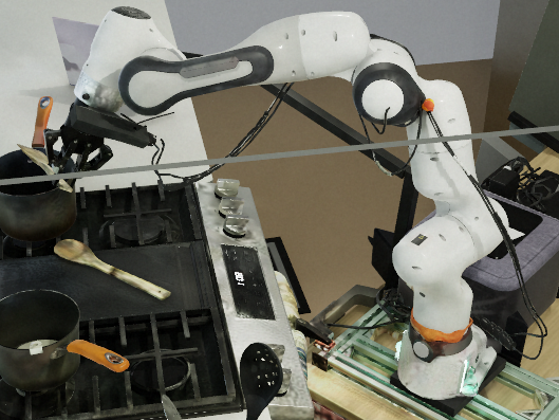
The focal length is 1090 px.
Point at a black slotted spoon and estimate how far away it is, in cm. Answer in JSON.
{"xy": [261, 401], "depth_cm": 162.7}
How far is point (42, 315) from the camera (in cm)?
203.7
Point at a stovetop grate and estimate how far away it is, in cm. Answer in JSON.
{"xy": [223, 353], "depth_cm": 202.7}
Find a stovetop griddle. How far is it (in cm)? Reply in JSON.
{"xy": [180, 271], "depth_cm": 224.6}
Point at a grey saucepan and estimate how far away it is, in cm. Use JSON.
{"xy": [35, 314], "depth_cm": 203.4}
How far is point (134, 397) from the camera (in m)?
2.020
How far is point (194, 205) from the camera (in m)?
2.466
